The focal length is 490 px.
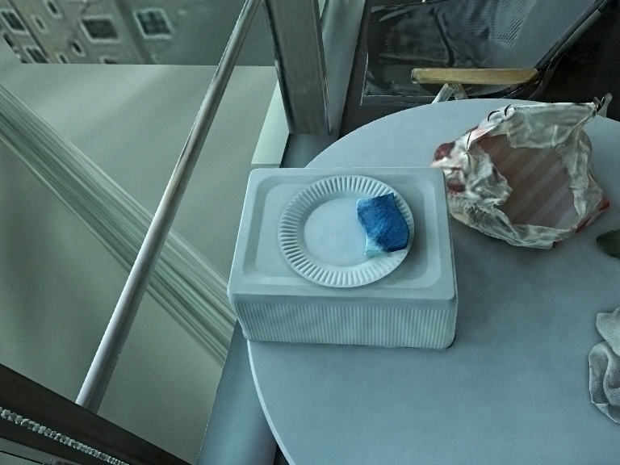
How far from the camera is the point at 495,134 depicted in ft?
3.169

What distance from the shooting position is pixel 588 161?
971mm

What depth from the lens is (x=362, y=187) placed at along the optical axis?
2.798 ft

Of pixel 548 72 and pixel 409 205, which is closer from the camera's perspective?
pixel 409 205

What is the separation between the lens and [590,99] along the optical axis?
2.157m

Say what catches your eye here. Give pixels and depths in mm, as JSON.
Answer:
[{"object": "white bag", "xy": [516, 155], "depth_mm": 1064}, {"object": "white plate", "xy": [320, 211], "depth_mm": 845}]

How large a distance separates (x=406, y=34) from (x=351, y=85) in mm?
497

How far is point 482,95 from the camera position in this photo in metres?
1.618

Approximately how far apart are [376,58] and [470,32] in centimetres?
38.8

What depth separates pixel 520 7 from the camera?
5.836 ft

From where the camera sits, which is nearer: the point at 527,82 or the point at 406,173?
the point at 406,173

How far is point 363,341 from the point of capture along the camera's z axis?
84.9cm

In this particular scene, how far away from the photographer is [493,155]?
107.1 cm

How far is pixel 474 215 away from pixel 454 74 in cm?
74.0

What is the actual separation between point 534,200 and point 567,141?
0.421 feet

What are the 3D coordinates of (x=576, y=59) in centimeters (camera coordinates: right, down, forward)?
(99.9, -64.8, 182.7)

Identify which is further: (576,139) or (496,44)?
(496,44)

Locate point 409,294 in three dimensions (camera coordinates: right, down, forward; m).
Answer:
(0.150, 0.093, 0.733)
